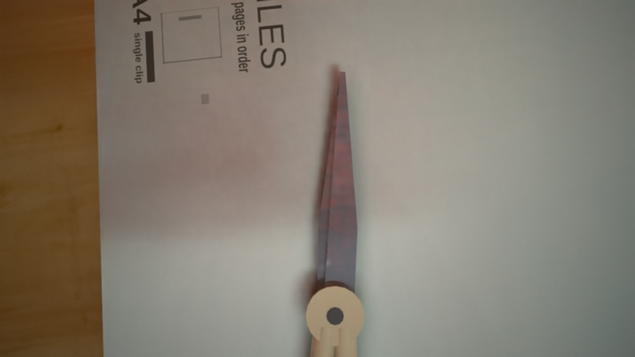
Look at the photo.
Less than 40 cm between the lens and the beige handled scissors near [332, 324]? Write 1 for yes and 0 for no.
1
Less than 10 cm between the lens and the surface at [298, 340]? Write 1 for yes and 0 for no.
0
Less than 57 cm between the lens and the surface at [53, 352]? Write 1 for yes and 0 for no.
1
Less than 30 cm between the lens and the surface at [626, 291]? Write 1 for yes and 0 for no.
1
